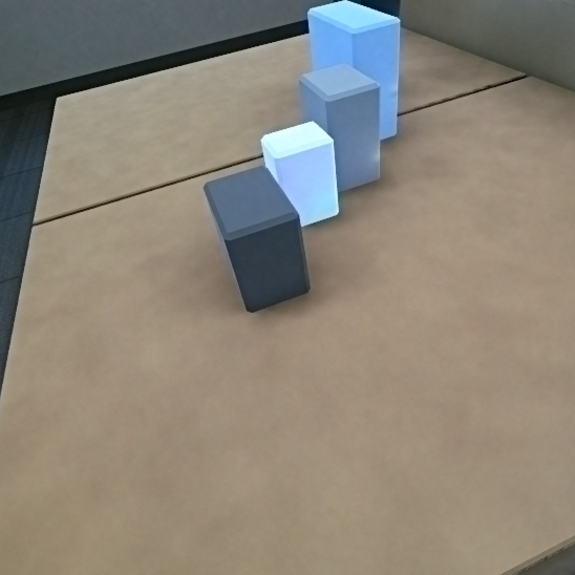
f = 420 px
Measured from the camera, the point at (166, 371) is seven inches away.
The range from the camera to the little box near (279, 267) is seven inches.
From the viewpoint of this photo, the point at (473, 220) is eight inches away.
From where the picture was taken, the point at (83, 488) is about five inches away.
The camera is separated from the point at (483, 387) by six inches.
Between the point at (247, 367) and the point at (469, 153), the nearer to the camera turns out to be the point at (247, 367).
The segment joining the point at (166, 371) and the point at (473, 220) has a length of six inches.
